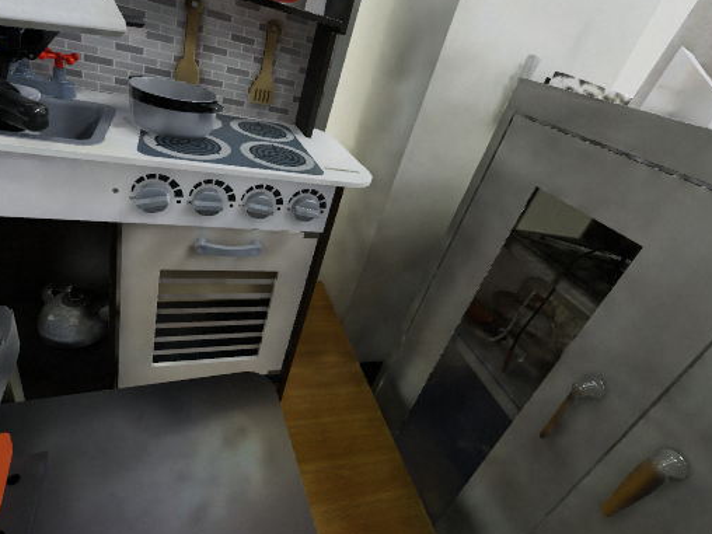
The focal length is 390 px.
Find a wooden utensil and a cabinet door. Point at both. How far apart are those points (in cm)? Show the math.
Wooden utensil: at (185, 65), depth ≈ 67.7 cm
Cabinet door: at (548, 372), depth ≈ 62.7 cm
Offset across the image ≈ 80.0 cm
Depth offset = 67.7 - 62.7 = 5.0 cm
Total distance = √(offset across the image² + depth offset²) = √(80.0² + 5.0²) = 80.2 cm
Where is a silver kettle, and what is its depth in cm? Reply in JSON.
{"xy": [73, 324], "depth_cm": 69.8}
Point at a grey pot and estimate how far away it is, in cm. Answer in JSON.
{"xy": [147, 94], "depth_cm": 51.6}
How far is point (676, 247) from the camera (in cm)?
48.8
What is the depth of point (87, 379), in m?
0.686
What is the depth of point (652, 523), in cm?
48.4
